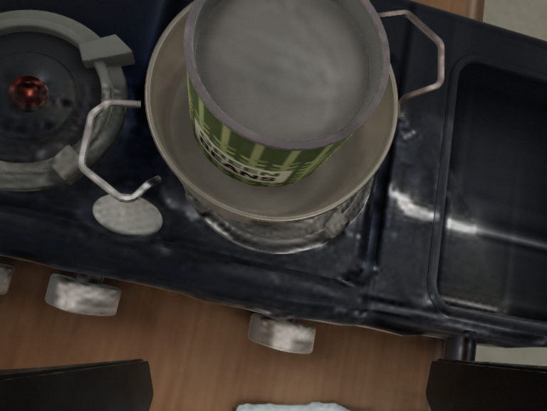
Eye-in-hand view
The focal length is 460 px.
The actual distance between pixel (x=60, y=174) and pixel (x=474, y=3) is close to 10 inches.
The distance between the lens and pixel (x=402, y=302) is 8 inches.
Pixel (x=409, y=125) sits 8 inches from the camera.
Between pixel (x=43, y=8) and pixel (x=525, y=36), the one lying at greater depth is pixel (x=525, y=36).
The distance separating pixel (x=409, y=125) and pixel (x=402, y=302) is roughly 3 inches.
The depth of pixel (x=474, y=3) is 11 inches.
The depth at pixel (x=60, y=174) is 7 inches.
